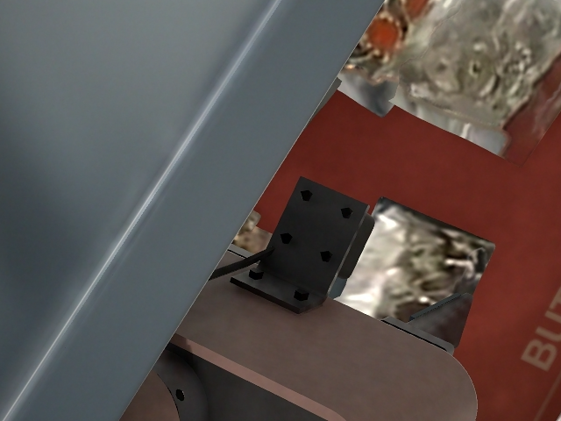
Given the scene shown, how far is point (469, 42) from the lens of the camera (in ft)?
2.299

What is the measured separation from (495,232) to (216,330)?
0.201 metres

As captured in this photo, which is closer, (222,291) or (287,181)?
(222,291)

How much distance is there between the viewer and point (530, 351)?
2.107 feet

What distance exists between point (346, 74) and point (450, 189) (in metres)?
0.075

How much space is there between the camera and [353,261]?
55.6 centimetres

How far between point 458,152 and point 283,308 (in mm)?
181

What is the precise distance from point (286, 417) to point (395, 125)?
252 millimetres

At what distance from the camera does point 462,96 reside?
2.267ft

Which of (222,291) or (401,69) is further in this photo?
(401,69)

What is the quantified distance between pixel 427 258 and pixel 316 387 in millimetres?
173

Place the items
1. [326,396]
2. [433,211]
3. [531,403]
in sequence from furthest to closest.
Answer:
[433,211]
[531,403]
[326,396]

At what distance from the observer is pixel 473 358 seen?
64.8 centimetres

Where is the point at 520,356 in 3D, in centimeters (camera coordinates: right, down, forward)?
(9.5, 5.8, 64.3)

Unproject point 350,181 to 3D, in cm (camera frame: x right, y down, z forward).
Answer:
(3.0, -1.3, 69.7)

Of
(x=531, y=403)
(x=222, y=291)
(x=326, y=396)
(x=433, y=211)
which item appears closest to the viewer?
(x=326, y=396)

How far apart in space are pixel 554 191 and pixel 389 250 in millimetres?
75

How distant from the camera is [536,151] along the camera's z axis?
0.677 metres

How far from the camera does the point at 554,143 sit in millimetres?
676

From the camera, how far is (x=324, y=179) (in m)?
0.701

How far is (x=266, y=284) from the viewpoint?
1.770 ft

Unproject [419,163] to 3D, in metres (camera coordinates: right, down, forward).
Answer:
(0.059, -0.020, 0.691)
